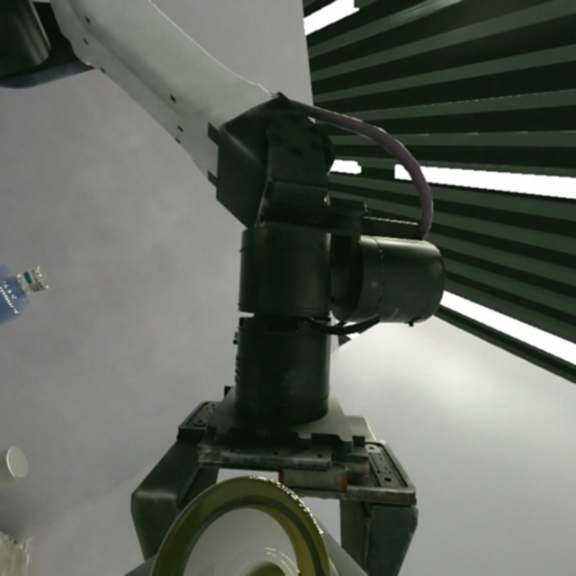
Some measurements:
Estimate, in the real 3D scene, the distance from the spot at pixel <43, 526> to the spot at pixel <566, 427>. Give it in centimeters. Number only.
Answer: 118.4
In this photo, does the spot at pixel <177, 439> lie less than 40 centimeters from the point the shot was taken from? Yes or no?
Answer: yes
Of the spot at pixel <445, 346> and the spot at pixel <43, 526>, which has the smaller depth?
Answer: spot at pixel <43, 526>
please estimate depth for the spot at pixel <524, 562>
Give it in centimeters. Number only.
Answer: 50.0
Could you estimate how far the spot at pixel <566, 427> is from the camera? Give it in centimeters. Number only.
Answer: 67.5
